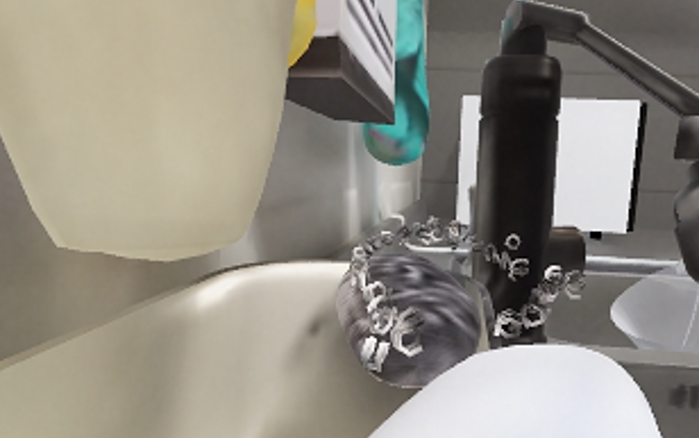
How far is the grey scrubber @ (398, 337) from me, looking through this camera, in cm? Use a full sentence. The distance from the camera to the grey scrubber @ (398, 337) is 7.8 centimetres.
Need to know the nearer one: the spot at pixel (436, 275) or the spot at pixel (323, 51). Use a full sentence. Looking at the spot at pixel (436, 275) and the spot at pixel (323, 51), the camera sits closer to the spot at pixel (436, 275).
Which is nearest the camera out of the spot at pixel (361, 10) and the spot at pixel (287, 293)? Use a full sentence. Between the spot at pixel (287, 293) and the spot at pixel (361, 10), the nearer to the camera turns out to be the spot at pixel (287, 293).
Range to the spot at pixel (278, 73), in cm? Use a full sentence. In camera coordinates, the spot at pixel (278, 73) has a depth of 6.6 centimetres.
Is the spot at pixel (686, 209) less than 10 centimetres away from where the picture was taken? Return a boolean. false
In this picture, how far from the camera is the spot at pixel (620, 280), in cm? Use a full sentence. The image puts the spot at pixel (620, 280) at a depth of 60.7 centimetres.
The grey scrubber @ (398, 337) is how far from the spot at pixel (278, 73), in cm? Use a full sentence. Measured point to point, the spot at pixel (278, 73) and the grey scrubber @ (398, 337) are 4.5 centimetres apart.
